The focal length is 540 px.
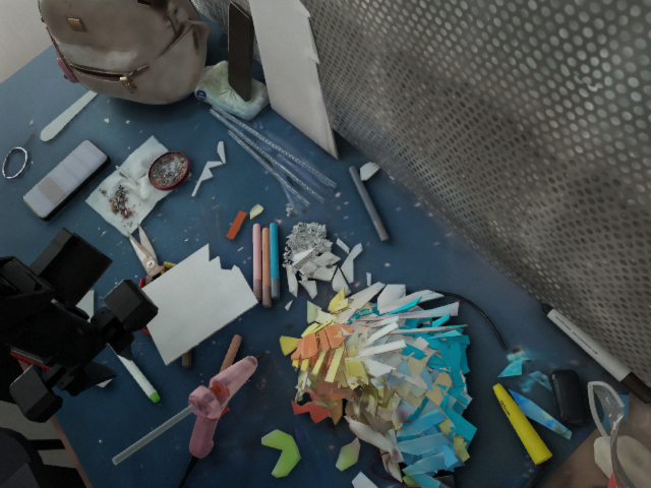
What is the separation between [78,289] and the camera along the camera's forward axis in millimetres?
566

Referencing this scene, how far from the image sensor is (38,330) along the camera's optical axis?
0.548 meters

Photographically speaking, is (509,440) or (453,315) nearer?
(509,440)

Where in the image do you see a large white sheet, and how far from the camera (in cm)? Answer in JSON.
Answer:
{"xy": [210, 292], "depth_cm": 75.5}

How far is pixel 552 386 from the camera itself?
2.023 feet

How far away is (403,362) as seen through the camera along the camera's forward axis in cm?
61.9

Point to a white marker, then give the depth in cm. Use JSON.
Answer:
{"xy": [132, 367], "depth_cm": 75.2}

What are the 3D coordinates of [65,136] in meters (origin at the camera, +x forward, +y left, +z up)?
(1.012, 0.486, 0.201)

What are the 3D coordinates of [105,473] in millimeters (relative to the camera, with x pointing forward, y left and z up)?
(706, 287, -299)

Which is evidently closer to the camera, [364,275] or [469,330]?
[469,330]

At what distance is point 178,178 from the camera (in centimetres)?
89.1

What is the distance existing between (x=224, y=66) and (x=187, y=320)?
465mm

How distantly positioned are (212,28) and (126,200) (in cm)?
39.3

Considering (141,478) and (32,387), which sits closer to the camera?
(32,387)

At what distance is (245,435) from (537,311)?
397 millimetres

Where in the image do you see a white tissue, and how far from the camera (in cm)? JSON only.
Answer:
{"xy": [121, 208], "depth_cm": 89.3}

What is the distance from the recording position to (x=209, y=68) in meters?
0.965

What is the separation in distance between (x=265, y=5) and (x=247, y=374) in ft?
1.591

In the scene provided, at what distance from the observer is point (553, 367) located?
25.07 inches

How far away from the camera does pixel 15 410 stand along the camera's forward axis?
5.339 feet
